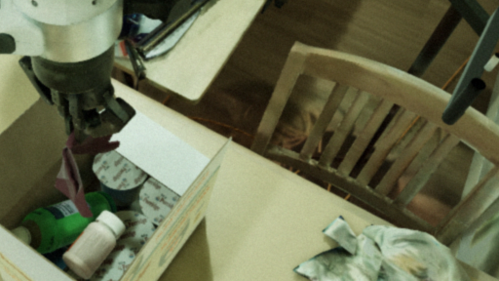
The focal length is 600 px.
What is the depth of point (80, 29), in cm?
44.7
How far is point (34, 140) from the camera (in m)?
0.857
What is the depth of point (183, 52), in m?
1.324
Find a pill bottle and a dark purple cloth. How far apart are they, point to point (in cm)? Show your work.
Pill bottle: at (78, 257), depth ≈ 84.4 cm
Dark purple cloth: at (69, 171), depth ≈ 67.8 cm
Difference in the image plane ≈ 15.3 cm
Depth difference = 84.4 − 67.8 = 16.6 cm
Straight-line distance = √(difference in the image plane² + depth difference²) = √(15.3² + 16.6²) = 22.6 cm
